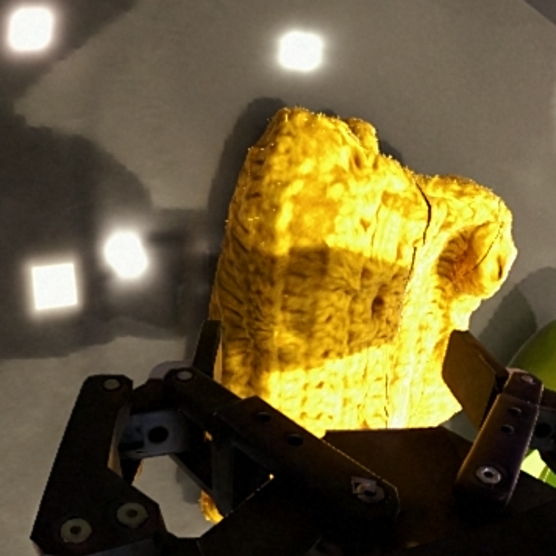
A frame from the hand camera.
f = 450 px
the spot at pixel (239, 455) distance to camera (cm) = 9.2
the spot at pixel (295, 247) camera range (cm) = 14.3
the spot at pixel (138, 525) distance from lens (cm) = 6.4
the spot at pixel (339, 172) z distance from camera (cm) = 14.5
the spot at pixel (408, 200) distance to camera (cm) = 15.2
